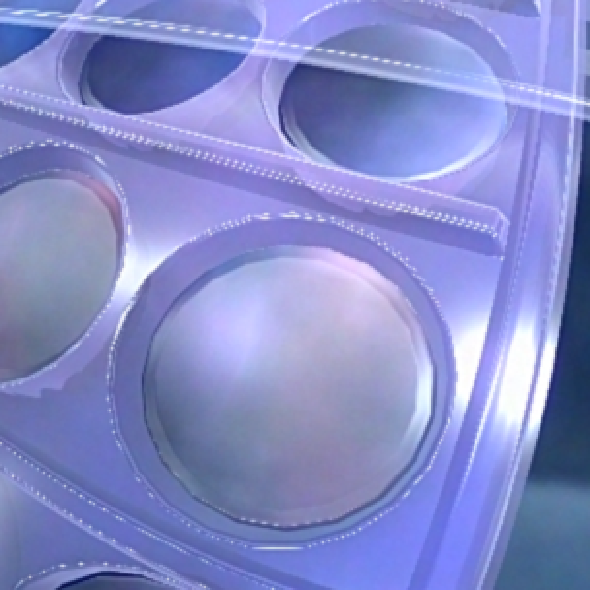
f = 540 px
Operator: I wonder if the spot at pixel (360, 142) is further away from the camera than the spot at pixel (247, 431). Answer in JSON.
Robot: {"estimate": true}
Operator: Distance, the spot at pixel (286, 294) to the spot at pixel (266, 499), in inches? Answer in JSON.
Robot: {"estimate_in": 1.7}
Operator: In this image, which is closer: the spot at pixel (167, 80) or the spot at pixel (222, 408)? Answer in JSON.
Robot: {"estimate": "spot at pixel (222, 408)"}
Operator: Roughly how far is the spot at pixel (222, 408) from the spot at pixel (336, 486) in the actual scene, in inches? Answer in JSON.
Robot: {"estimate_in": 1.1}
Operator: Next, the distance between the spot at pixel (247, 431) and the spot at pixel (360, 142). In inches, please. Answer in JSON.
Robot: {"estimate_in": 2.9}
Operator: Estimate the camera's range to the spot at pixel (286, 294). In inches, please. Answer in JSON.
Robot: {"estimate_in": 4.7}
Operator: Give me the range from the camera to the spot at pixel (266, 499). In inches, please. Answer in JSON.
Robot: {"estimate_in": 4.0}
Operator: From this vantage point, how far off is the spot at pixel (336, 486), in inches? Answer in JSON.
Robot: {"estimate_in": 4.0}
